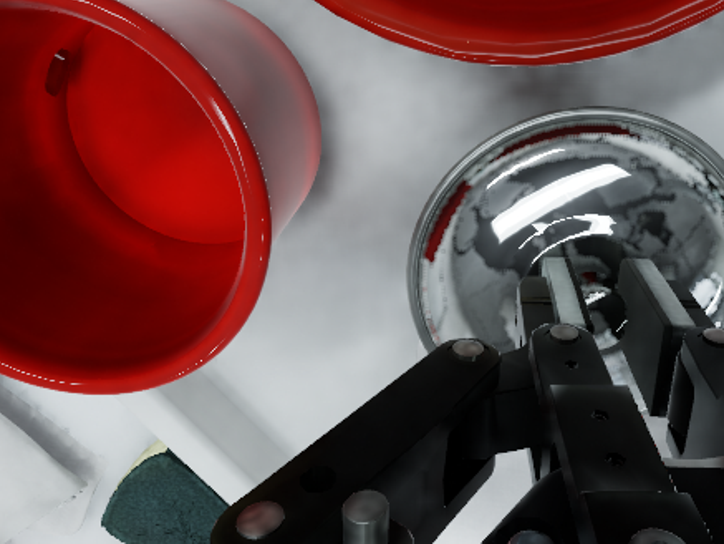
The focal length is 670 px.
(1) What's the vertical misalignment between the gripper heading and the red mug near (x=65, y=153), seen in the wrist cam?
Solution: up 2.4 centimeters
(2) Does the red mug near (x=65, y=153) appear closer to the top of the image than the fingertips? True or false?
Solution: true
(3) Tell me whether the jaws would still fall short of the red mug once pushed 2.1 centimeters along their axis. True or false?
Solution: true
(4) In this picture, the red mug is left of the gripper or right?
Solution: left
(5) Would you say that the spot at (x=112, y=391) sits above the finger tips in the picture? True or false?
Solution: false
